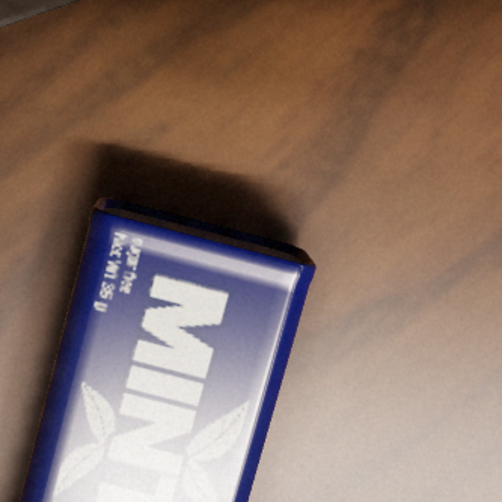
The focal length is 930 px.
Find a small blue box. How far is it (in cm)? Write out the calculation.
Position in the image: (171, 424)
Opposite edges: (51, 376), (268, 430)
Apparent size = √((268 - 51)² + (430 - 376)²) = 224 px
Actual size ≈ 3.9 cm
Distance from the camera = focal length · actual size / apparent size = 930 · 3.9 / 224 = 16.2 cm
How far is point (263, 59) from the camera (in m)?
0.177
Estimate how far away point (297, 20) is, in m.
0.176
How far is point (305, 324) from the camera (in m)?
0.183
